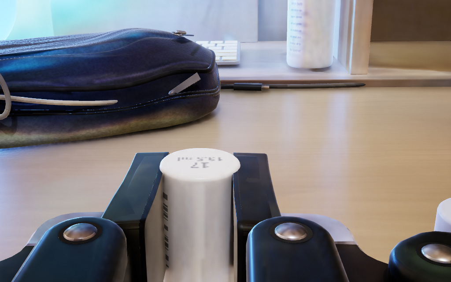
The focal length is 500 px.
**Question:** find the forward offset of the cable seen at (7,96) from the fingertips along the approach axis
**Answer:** 205 millimetres

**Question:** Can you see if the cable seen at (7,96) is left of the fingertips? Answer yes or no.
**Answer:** yes

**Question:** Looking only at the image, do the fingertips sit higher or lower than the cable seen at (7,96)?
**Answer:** lower

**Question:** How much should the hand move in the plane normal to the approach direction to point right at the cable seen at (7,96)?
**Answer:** left by 134 millimetres; down by 22 millimetres

